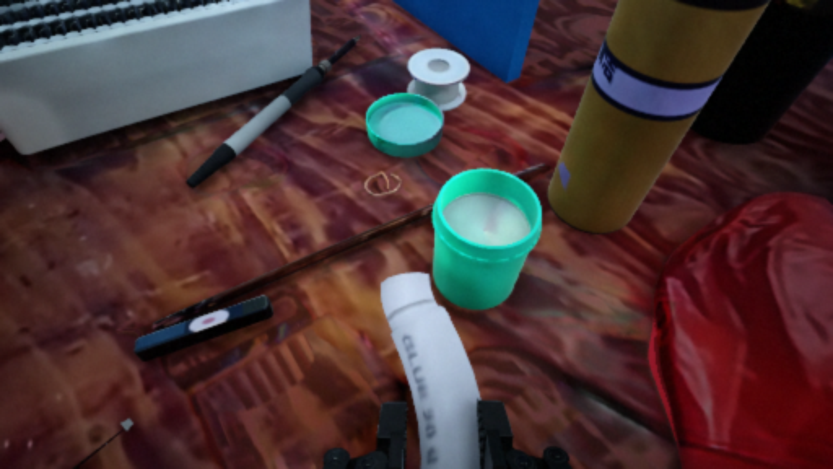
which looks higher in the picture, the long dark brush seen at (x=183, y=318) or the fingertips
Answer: The long dark brush seen at (x=183, y=318)
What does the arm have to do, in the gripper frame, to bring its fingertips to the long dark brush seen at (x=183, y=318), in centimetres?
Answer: left by 15.3; down by 3.0; forward by 12.3
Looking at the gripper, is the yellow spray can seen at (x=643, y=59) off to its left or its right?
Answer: right
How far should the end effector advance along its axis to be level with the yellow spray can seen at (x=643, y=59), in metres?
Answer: 0.122
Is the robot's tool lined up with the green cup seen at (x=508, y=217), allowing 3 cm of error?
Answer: No
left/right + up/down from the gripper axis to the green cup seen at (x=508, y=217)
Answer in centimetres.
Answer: right by 4.7; up by 2.9
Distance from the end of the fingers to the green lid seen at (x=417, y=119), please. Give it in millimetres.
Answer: 294
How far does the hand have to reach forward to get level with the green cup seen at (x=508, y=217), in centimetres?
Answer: 14.4
